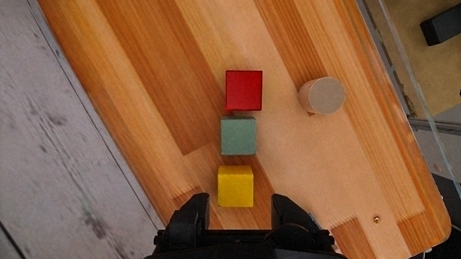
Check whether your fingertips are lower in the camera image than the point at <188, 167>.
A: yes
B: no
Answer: A
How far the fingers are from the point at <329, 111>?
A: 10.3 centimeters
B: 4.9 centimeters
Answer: A
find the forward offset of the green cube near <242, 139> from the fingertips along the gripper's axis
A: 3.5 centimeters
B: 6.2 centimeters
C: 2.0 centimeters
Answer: C
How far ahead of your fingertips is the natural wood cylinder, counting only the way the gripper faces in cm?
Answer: 1.8 centimeters.
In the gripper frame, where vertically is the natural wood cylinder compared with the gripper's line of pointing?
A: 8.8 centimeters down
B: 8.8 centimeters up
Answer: B
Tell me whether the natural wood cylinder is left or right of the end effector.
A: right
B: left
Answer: A
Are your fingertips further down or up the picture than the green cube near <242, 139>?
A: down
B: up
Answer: A
